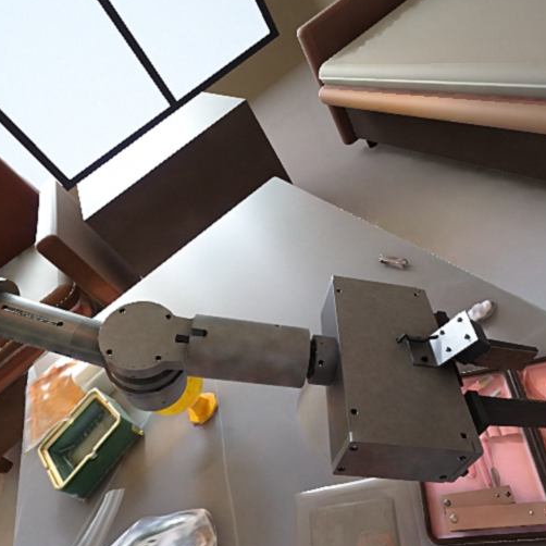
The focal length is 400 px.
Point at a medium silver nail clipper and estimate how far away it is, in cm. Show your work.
Position in the image: (481, 495)
Endpoints: (442, 504), (512, 493)
Size in the image = √((512 − 442)² + (504 − 493)²) = 71 px
True size ≈ 5.5 cm
Depth = focal length × true size ÷ size in the image = 400 × 5.5 ÷ 71 = 31.0 cm
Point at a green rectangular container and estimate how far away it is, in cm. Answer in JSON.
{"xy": [82, 451], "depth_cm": 59.7}
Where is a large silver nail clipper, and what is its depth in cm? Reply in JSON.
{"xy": [476, 522], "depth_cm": 32.2}
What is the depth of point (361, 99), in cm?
134.9
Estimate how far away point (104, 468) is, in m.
0.556
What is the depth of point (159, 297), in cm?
82.8
